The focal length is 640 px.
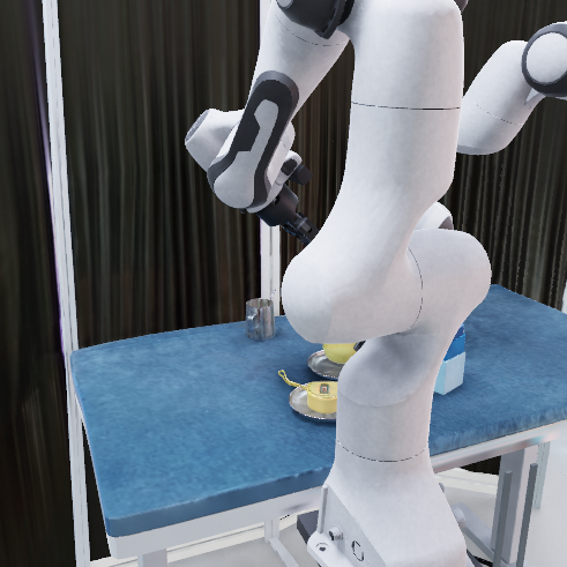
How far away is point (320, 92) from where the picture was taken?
1.605 metres

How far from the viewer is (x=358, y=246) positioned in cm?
62.6

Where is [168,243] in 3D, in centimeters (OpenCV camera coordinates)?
(-26.4, -9.3, 146.7)

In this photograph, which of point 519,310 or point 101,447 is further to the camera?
point 519,310

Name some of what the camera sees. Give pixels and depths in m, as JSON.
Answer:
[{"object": "yellow wedge", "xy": [325, 397], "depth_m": 1.103}, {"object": "silver metal pouring kettle", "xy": [259, 315], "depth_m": 1.412}, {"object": "metal plate", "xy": [295, 397], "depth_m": 1.162}]

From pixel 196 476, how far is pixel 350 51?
1177 millimetres

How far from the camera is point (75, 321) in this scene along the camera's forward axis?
56.64 inches

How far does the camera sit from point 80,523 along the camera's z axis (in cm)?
158.9

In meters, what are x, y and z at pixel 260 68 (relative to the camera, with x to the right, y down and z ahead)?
(-0.030, -0.277, 0.822)

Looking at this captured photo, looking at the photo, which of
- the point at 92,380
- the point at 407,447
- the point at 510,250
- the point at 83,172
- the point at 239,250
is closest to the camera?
the point at 407,447

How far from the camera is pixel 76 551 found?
160.3 cm

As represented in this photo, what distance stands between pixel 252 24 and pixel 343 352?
0.750 metres

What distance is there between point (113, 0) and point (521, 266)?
49.04 inches

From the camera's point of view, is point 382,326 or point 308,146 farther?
point 308,146

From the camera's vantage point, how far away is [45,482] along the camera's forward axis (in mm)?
1527

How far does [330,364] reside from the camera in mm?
1305

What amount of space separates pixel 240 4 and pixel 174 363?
0.784m

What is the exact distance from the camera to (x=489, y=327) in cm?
150.5
